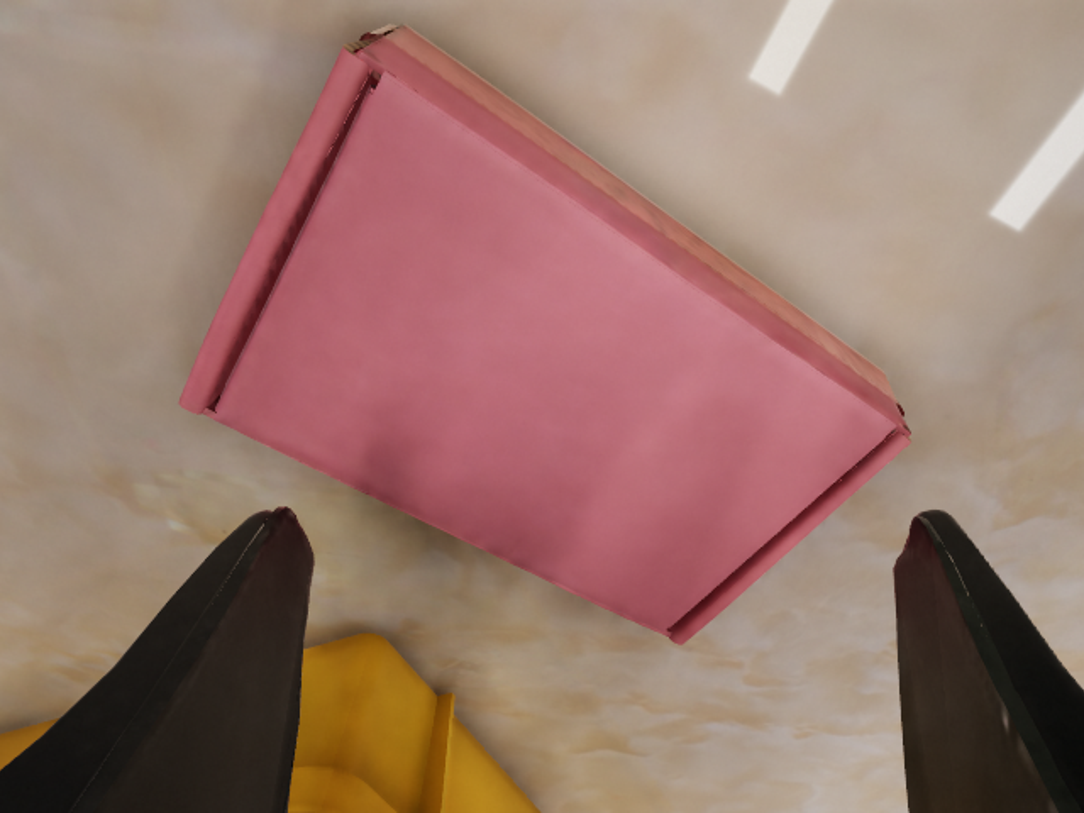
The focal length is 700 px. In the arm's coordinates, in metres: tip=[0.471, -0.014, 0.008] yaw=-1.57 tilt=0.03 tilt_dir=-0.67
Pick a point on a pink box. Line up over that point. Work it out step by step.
Pink box: at (520, 412)
Going straight down, the gripper lands at: (603, 418)
Gap right in the picture ~ -0.016 m
Gap up in the picture ~ 0.002 m
Picture right, in the arm's axes = (cos(yaw), sin(yaw)) = (cos(-1.57), sin(-1.57)) = (0.001, -1.000)
Picture up, in the arm's axes = (-sin(yaw), cos(yaw)) = (1.000, 0.001)
Move = gap right * picture right + gap up * picture up = -0.016 * (0.001, -1.000) + 0.002 * (1.000, 0.001) = (0.002, 0.016) m
Target = tip + move = (0.471, -0.014) + (0.002, 0.016) = (0.473, 0.002) m
Distance to move = sqrt(0.002**2 + 0.016**2) = 0.016 m
Lined up before moving (within 0.02 m)? 0.016 < 0.02, so yes
